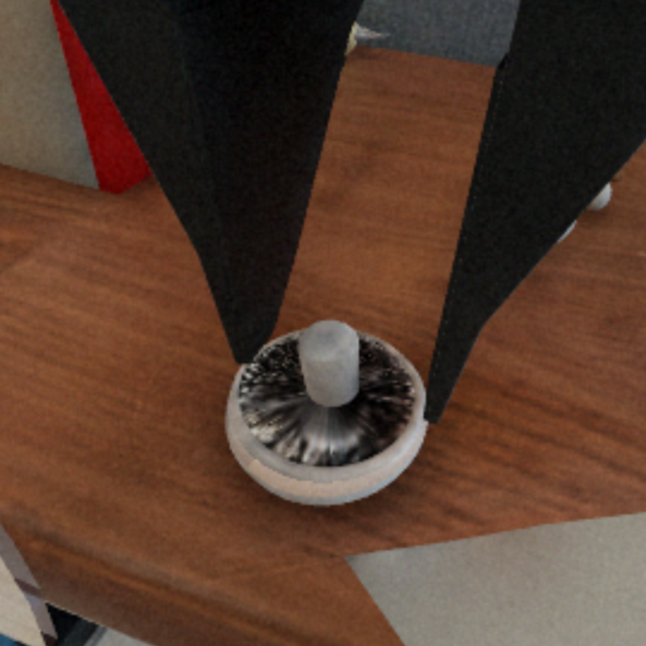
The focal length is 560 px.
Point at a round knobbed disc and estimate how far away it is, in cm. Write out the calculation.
Pixel: (293, 427)
Endpoints: (258, 482), (394, 347)
Span in pixels = √((394 − 258)² + (482 − 347)²) = 192 px
Physical span ≈ 4.6 cm
Distance from the camera = focal length × physical span ÷ span in pixels = 560 × 4.6 ÷ 192 = 13.4 cm
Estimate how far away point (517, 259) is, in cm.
8.3
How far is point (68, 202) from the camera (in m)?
0.226
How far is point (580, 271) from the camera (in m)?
0.214
